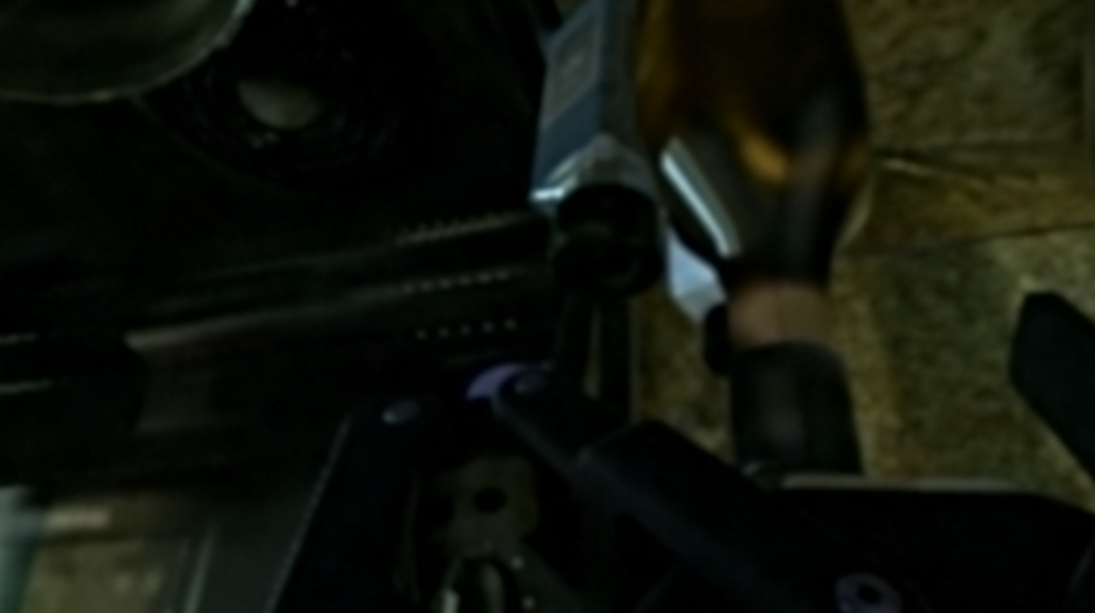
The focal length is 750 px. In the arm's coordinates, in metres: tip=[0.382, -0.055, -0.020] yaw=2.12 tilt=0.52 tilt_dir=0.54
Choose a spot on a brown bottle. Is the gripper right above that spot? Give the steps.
Brown bottle: pixel (719, 127)
Where the gripper would land: (761, 87)
Gap right in the picture ≈ -0.012 m
Gap up in the picture ≈ -0.006 m
Picture right, in the arm's axes = (cos(yaw), sin(yaw)) = (cos(2.12), sin(2.12)) = (-0.522, 0.853)
Picture up, in the arm's axes = (-sin(yaw), cos(yaw)) = (-0.853, -0.522)
Move = gap right * picture right + gap up * picture up = -0.012 * (-0.522, 0.853) + (-0.006) * (-0.853, -0.522) = (0.011, -0.007) m
Target = tip + move = (0.382, -0.055) + (0.011, -0.007) = (0.393, -0.062) m
Distance to move = sqrt(0.011^2 + (-0.007)^2) = 0.013 m
Lined up (within 0.02 m)? 0.013 < 0.02, so yes
